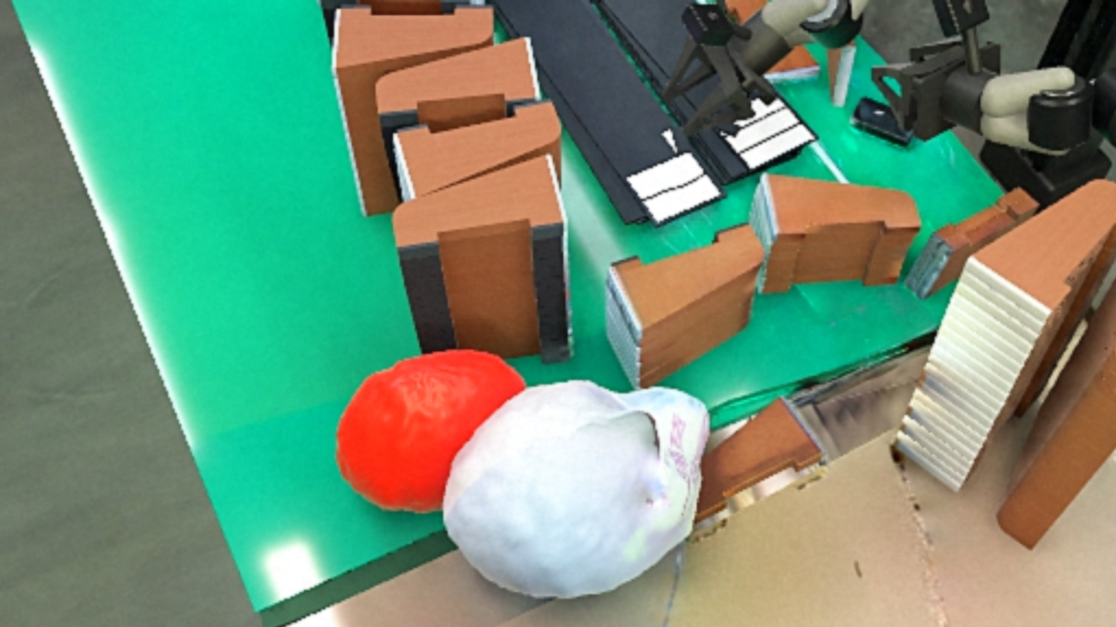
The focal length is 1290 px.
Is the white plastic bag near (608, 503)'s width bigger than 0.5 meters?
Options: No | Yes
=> No
